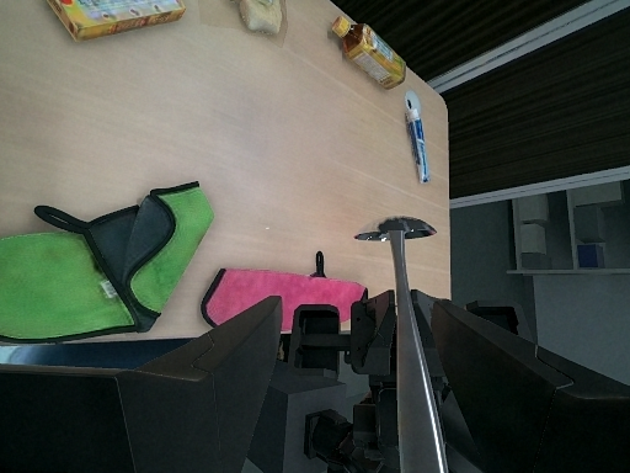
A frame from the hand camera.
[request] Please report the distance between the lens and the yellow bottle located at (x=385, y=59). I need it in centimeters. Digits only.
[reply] 71.0
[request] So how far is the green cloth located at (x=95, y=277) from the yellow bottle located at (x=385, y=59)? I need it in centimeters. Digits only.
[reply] 69.4
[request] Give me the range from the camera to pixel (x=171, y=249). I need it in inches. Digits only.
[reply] 15.7
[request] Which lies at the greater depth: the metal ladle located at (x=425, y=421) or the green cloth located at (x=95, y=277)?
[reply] green cloth
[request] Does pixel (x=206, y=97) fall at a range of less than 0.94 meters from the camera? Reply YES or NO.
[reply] YES
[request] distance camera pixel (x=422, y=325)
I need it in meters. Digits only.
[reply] 0.209
